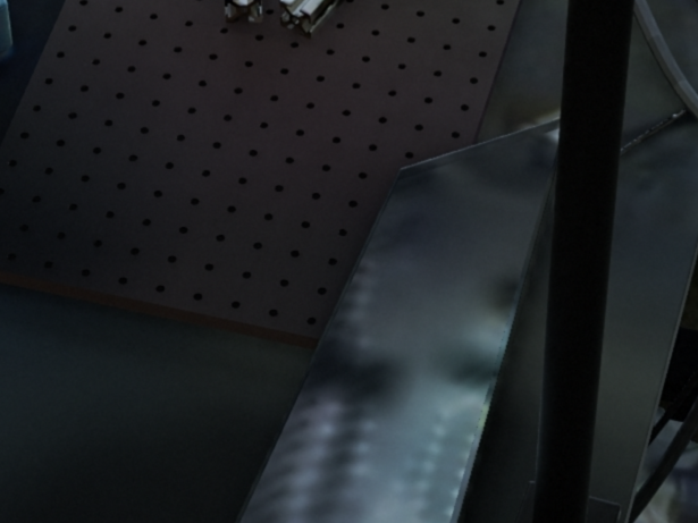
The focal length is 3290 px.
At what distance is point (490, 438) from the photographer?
2074mm

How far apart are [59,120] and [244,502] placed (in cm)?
35.0

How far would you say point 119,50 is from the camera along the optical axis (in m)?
2.265

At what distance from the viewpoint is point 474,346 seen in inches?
81.93

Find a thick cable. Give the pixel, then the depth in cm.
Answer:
[650, 486], 245.9 cm

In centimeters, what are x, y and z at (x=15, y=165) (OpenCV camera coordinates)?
(-22.3, -6.4, 220.2)

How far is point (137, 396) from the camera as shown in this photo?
2.096 m

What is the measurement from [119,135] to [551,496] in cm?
44.5

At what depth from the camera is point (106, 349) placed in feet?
6.953

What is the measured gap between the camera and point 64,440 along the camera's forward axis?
2.074 metres

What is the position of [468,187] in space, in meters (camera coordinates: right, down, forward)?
(0.078, -0.049, 2.163)

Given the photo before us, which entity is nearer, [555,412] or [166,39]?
[555,412]

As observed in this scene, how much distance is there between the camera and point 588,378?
1856 mm

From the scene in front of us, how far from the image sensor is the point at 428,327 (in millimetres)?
2091

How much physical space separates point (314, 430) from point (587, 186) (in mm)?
379

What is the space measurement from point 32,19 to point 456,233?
1.197 feet

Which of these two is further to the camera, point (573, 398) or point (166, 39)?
point (166, 39)

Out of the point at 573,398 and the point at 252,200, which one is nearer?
the point at 573,398
